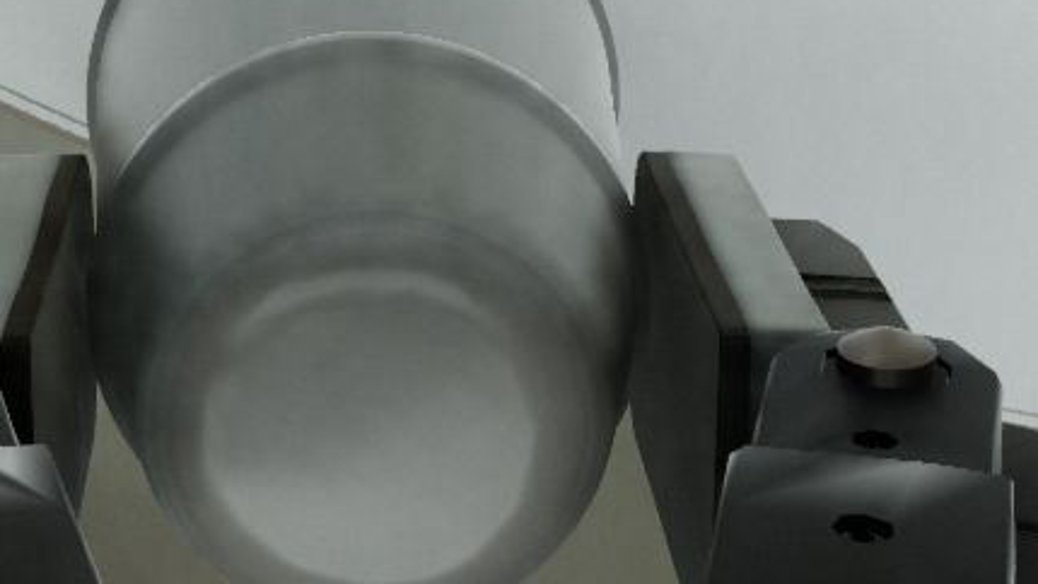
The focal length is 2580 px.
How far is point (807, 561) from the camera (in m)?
0.106
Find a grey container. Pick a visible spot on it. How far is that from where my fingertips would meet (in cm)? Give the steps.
Where the fingertips would meet: at (363, 283), depth: about 18.6 cm
Grey container: at (261, 78), depth: about 16.8 cm
Forward = object depth - fingertip depth = 16.8 - 18.6 = -1.8 cm
Right of the fingertips: about -0.7 cm
Down from the fingertips: about -1.6 cm
Straight-line distance = sqrt(forward^2 + right^2 + down^2) = sqrt((-1.8)^2 + (-0.7)^2 + (-1.6)^2) = 2.5 cm
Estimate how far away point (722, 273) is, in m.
0.155
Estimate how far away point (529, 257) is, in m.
0.153
